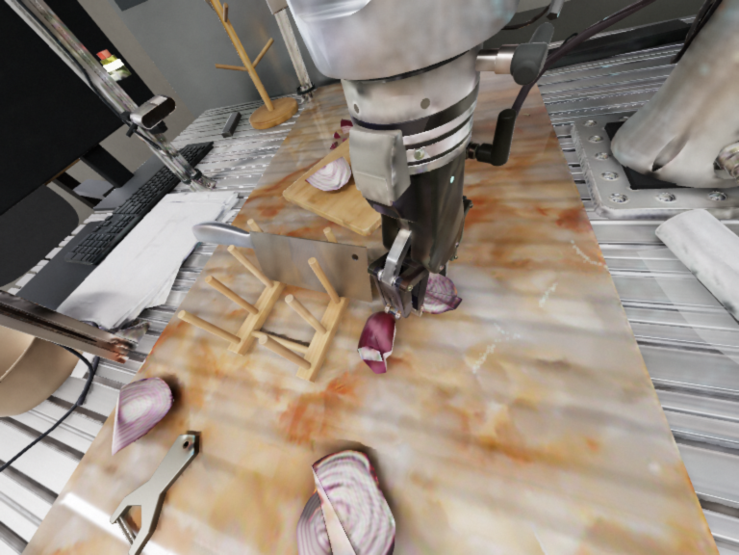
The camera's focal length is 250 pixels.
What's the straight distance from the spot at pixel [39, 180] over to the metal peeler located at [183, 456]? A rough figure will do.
77 cm
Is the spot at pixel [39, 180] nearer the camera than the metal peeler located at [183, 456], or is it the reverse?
The metal peeler located at [183, 456]
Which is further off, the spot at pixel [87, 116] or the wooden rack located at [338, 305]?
The spot at pixel [87, 116]
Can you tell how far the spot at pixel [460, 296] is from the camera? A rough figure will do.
31 cm
